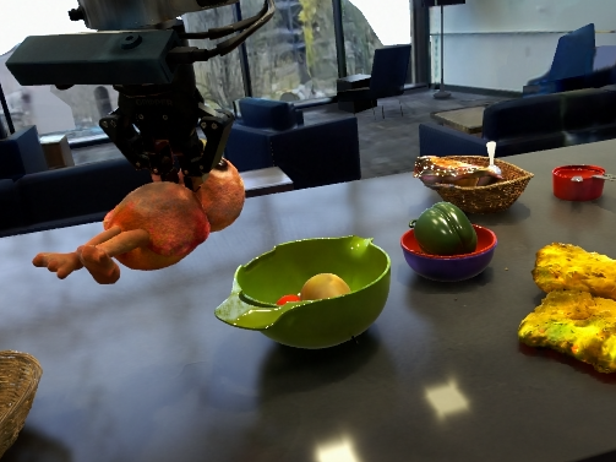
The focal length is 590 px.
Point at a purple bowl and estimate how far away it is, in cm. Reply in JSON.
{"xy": [448, 272], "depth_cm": 80.8}
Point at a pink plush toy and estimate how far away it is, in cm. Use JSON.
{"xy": [145, 221], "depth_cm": 52.8}
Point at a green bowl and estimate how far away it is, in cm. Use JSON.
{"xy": [310, 319], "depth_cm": 62.7}
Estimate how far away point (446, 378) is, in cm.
62.6
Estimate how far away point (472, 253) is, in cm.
83.2
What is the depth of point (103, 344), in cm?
76.3
